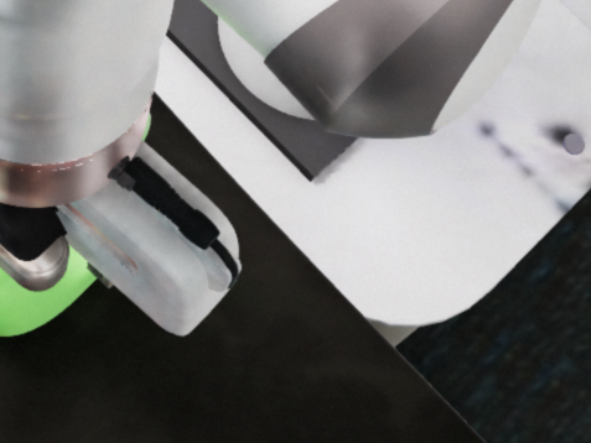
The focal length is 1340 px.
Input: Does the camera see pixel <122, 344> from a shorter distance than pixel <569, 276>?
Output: yes
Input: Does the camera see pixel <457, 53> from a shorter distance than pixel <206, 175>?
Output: yes
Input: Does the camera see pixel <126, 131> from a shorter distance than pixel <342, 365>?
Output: yes
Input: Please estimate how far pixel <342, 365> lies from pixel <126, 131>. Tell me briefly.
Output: The direct distance between pixel <342, 365> and pixel <126, 131> works out to 12.2 inches.
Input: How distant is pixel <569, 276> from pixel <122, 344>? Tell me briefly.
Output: Going straight from pixel <122, 344> to pixel <569, 276> covers 31.1 inches.
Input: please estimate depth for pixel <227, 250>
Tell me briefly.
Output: The camera sees pixel <227, 250> at a depth of 20.2 inches.
